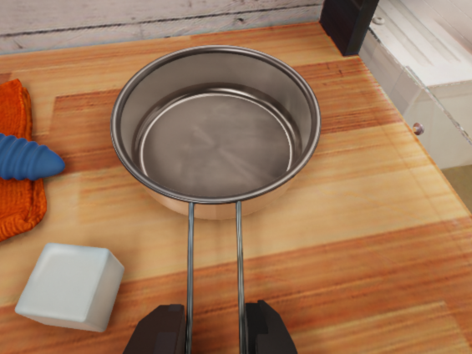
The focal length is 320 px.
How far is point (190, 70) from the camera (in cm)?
18.3
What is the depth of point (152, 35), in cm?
23.2
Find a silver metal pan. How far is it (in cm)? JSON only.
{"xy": [185, 129], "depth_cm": 18.0}
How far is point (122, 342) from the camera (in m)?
0.119
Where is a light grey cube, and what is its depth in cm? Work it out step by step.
Location: (71, 300)
Opposite edges: (31, 273), (115, 298)
Size in pixels = sqrt((115 - 31)^2 + (298 - 273)^2) = 88 px
True size: about 3.2 cm
Distance = focal length * true size / size in pixels = 320 * 3.2 / 88 = 11.6 cm
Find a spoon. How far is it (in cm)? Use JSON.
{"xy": [7, 153], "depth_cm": 14.9}
